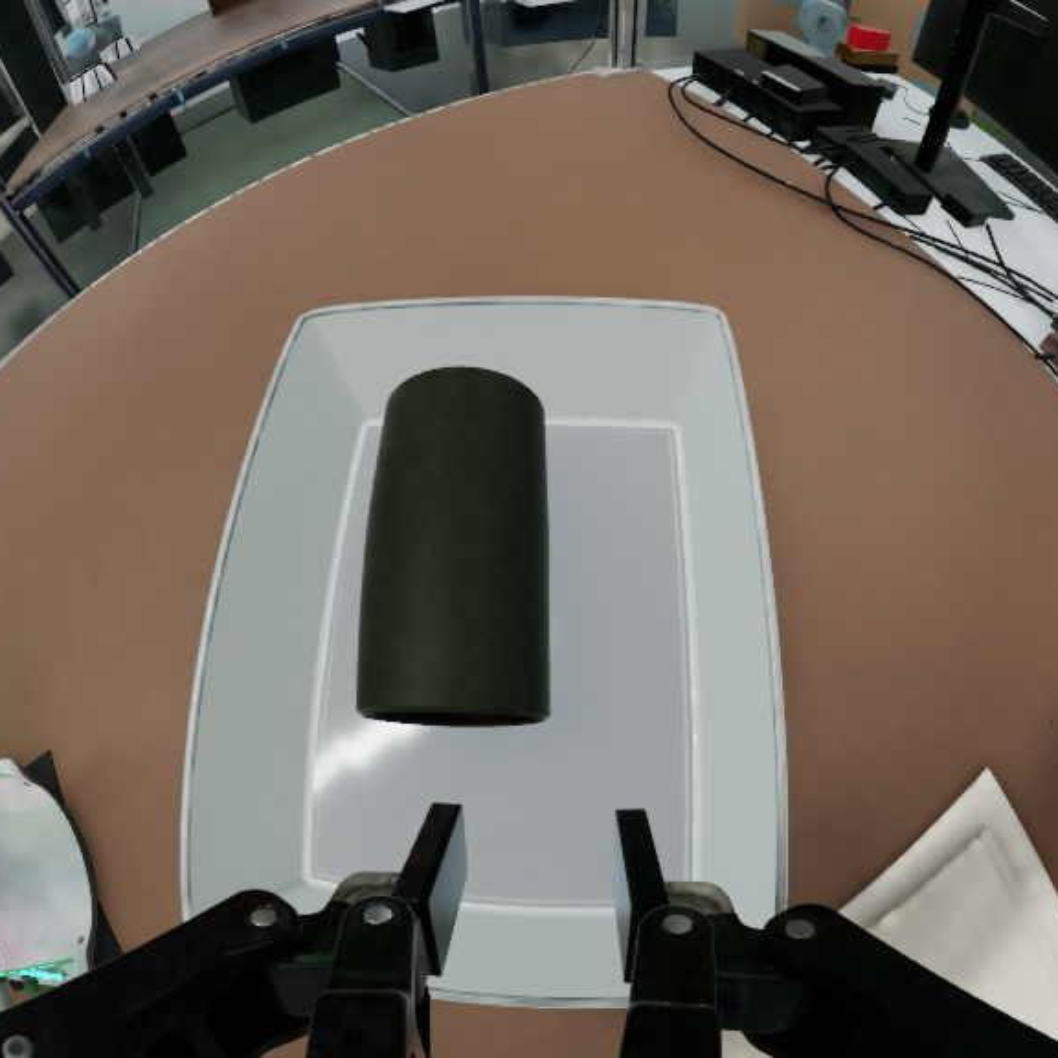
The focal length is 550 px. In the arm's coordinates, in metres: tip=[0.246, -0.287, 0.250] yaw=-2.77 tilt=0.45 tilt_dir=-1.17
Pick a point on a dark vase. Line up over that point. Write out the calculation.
Dark vase: pixel (480, 603)
Spot straight below the gripper: (559, 794)
Gap right in the image ≈ -0.030 m
Gap up in the image ≈ 0.082 m
Image right, in the arm's axes = (cos(yaw), sin(yaw)) = (cos(-2.77), sin(-2.77)) = (-0.932, -0.363)
Image up, in the arm's axes = (-sin(yaw), cos(yaw)) = (0.363, -0.932)
Move = gap right × image right + gap up × image up = -0.030 × (-0.932, -0.363) + 0.082 × (0.363, -0.932) = (0.058, -0.066) m
New position = tip + move = (0.246, -0.287) + (0.058, -0.066) = (0.304, -0.353) m
Distance to move = √(0.058² + (-0.066)²) = 0.088 m
Lined up before the move (within 0.02 m)? 0.088 ≥ 0.02, so no
